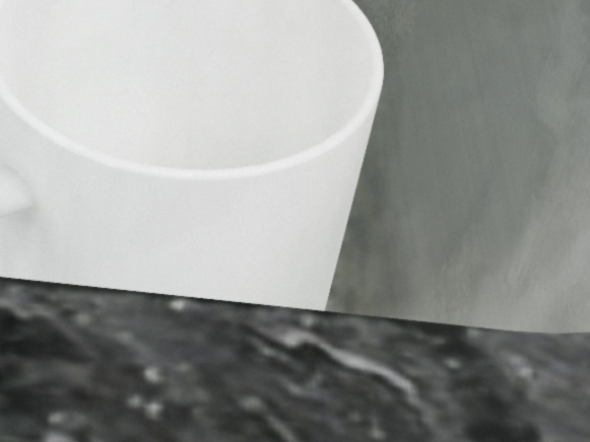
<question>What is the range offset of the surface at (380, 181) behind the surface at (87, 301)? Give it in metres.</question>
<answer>Approximately 0.23 m.</answer>
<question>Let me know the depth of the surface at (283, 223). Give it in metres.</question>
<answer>Somewhere near 0.31 m.</answer>
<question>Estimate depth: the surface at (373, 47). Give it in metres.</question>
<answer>Looks like 0.32 m.</answer>
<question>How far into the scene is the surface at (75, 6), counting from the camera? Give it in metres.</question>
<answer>I'd say 0.34 m.</answer>
